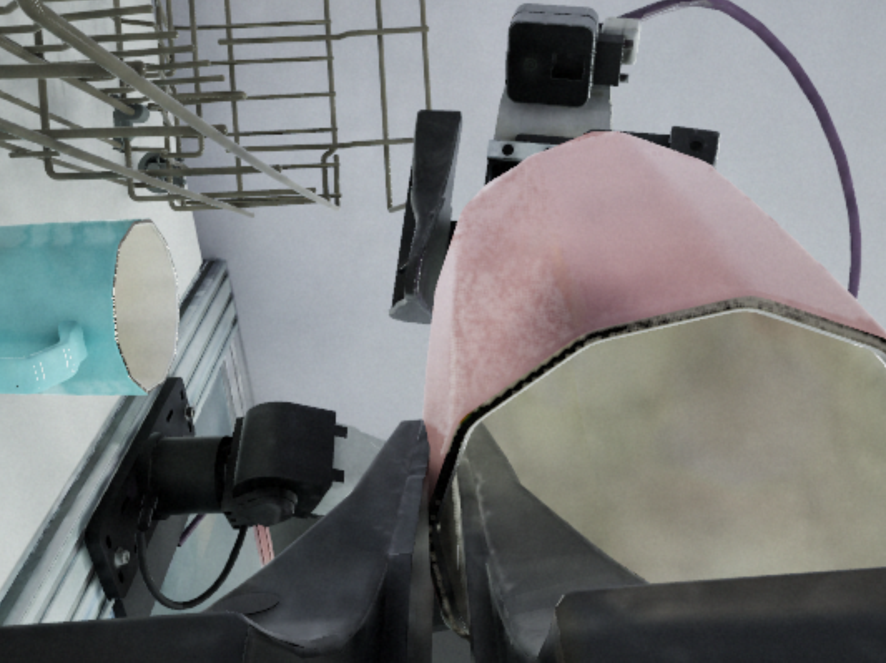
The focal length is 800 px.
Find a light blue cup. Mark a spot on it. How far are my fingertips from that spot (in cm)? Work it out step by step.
Where the fingertips would meet: pixel (436, 411), depth ≈ 14.2 cm
Light blue cup: pixel (44, 279), depth ≈ 34.1 cm
Ahead = object depth - fingertip depth = 34.1 - 14.2 = 19.9 cm
Right of the fingertips ≈ -17.7 cm
Down from the fingertips ≈ -3.6 cm
Total distance = √(ahead² + right² + down²) = √(19.9² + (-17.7)² + (-3.6)²) = 26.9 cm
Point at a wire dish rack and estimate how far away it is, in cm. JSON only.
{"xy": [165, 171], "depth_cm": 43.1}
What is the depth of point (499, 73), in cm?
80.5
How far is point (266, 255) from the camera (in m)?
0.896
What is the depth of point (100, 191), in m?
0.588
